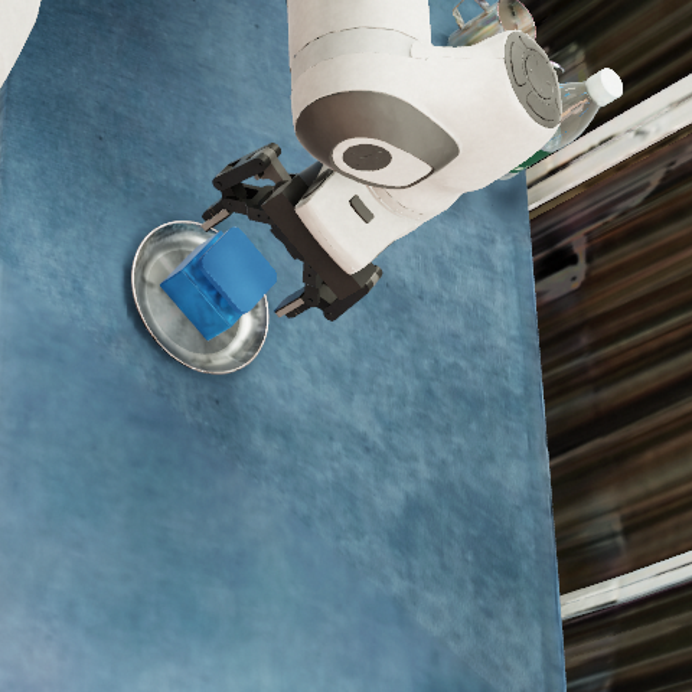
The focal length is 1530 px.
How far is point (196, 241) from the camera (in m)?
1.31
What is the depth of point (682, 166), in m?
1.63
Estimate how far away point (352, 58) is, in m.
0.97
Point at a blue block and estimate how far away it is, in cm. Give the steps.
Position in the image: (228, 268)
Opposite edges: (183, 313), (257, 249)
Size in the image = sqrt((257 - 183)^2 + (313 - 249)^2) = 98 px
Physical size: about 8.2 cm
Distance from the camera = focal length * physical size / size in the image = 1530 * 8.2 / 98 = 128.0 cm
